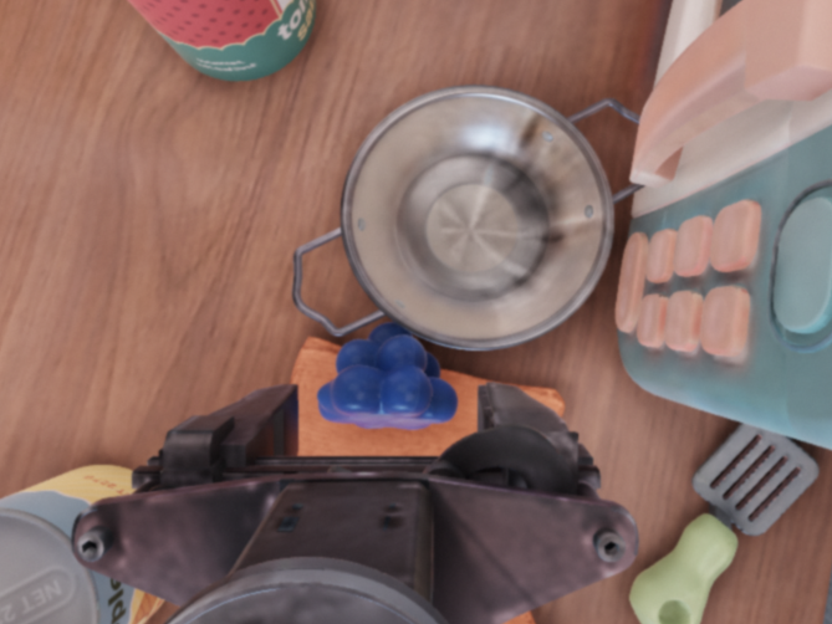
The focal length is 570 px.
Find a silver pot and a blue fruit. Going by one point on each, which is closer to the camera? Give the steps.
Silver pot: at (489, 235), depth ≈ 23.3 cm
Blue fruit: at (381, 364), depth ≈ 18.9 cm
Compare the depths: 18.9 < 23.3
Closer to the camera: blue fruit
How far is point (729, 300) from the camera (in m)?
0.136
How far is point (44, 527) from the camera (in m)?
0.167
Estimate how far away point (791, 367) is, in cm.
11.4
